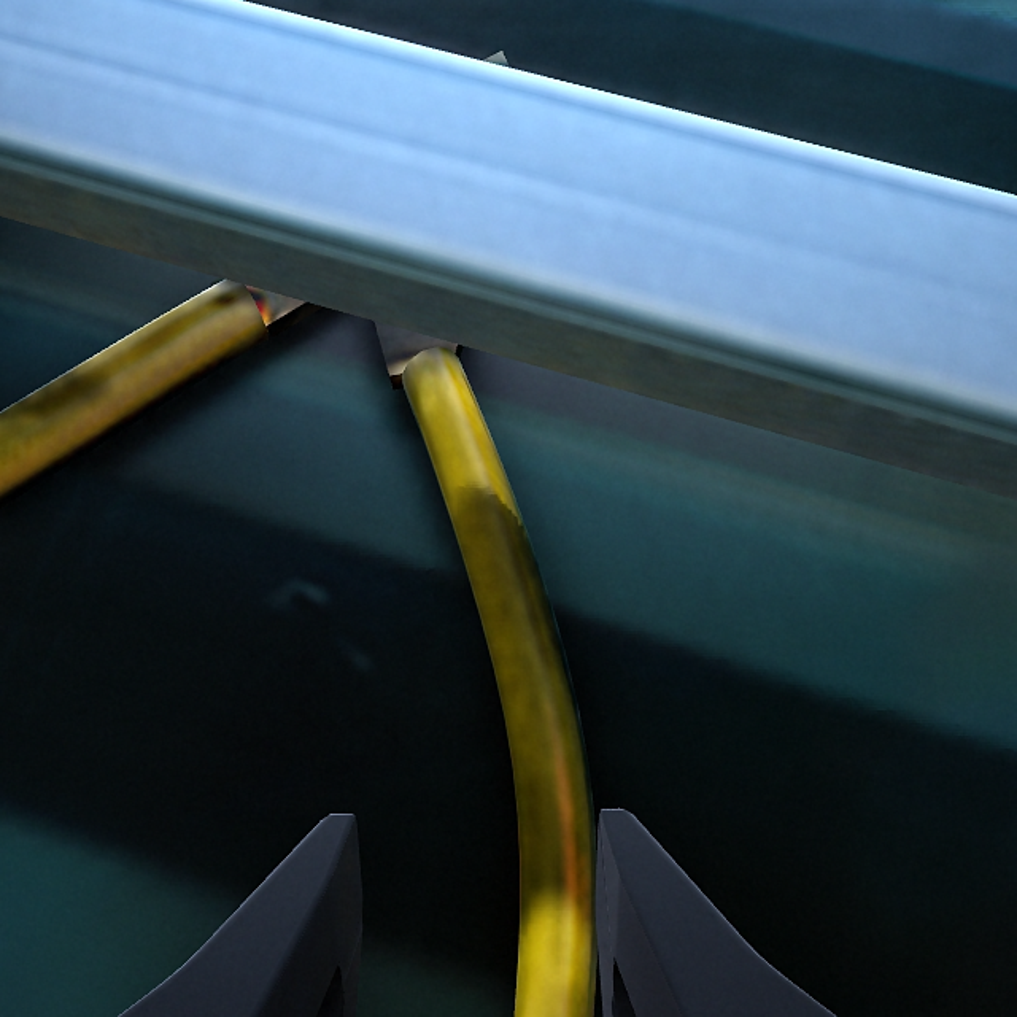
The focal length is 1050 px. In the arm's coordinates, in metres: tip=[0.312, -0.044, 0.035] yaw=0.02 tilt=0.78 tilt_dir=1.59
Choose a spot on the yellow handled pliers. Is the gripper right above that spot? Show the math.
Yellow handled pliers: pixel (434, 383)
Spot straight below the gripper: (481, 865)
Error right in the picture ≈ -0.006 m
Error up in the picture ≈ 0.062 m
Picture right, in the arm's axes = (cos(yaw), sin(yaw)) = (cos(0.02), sin(0.02)) = (1.000, 0.020)
Picture up, in the arm's axes = (-sin(yaw), cos(yaw)) = (-0.020, 1.000)
Move = error right · picture right + error up · picture up = -0.006 · (1.000, 0.020) + 0.062 · (-0.020, 1.000) = (-0.007, 0.062) m
Target = tip + move = (0.312, -0.044) + (-0.007, 0.062) = (0.305, 0.018) m
Distance to move = √((-0.007)² + 0.062²) = 0.062 m
Lined up (within 0.02 m)? 0.062 ≥ 0.02, so no
